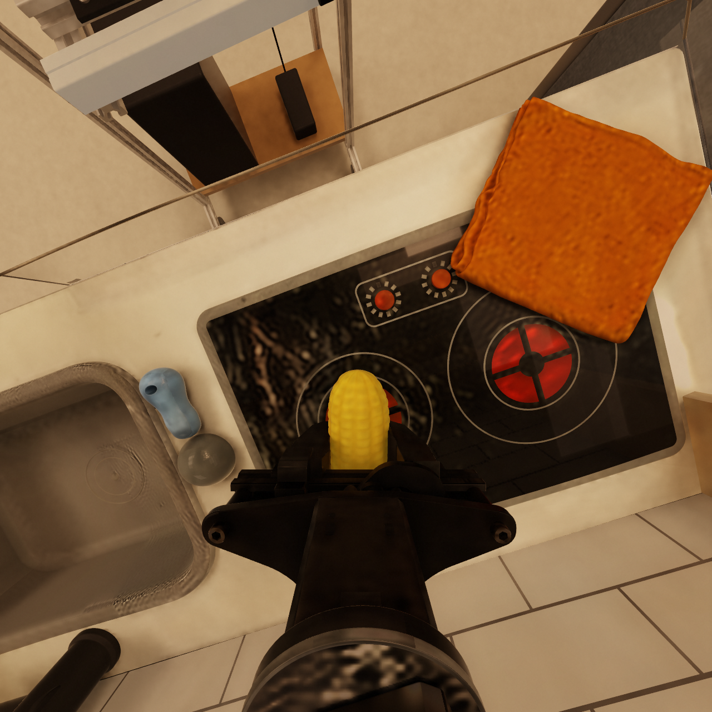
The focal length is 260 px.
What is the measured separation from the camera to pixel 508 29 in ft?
2.42

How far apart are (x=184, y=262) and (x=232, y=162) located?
0.68 m

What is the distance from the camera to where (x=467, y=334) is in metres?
0.16

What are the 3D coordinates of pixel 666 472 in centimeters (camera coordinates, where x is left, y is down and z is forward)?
(-21.1, 7.9, 17.4)

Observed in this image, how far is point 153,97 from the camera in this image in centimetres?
44.6

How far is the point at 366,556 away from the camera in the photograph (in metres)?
0.06

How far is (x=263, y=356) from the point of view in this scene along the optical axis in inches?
6.41

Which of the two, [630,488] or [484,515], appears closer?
[484,515]

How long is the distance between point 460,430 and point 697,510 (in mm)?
162

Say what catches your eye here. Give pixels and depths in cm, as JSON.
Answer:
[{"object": "blue-handled toy", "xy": [217, 463], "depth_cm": 16.2}, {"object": "orange cloth", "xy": [586, 268], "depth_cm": 14.6}]

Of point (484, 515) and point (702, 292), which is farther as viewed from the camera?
point (702, 292)

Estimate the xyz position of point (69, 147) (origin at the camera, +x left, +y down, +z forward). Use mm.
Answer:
(876, -637, 783)

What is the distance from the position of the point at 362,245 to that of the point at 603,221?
13.4cm

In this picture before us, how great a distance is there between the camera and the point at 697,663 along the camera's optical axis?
0.11 m

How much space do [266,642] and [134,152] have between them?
0.77 meters

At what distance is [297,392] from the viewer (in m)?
0.17

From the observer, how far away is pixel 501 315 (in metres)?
0.16
